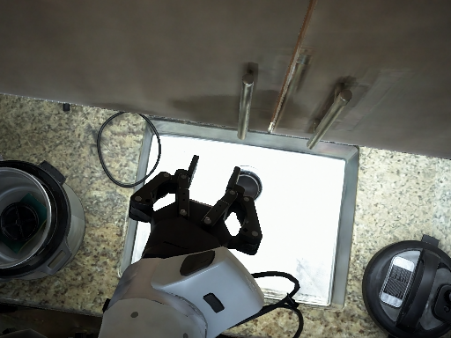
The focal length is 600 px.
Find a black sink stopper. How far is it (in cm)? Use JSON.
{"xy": [16, 227], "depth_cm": 127.8}
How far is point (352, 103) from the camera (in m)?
0.663
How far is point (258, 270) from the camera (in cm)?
151.5
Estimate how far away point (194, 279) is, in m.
0.477
